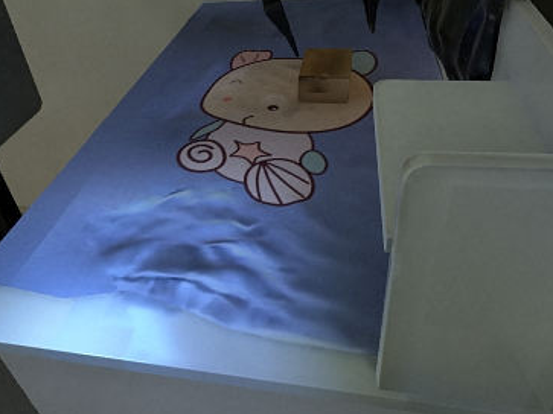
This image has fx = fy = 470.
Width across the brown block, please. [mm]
61

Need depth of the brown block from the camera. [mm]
569

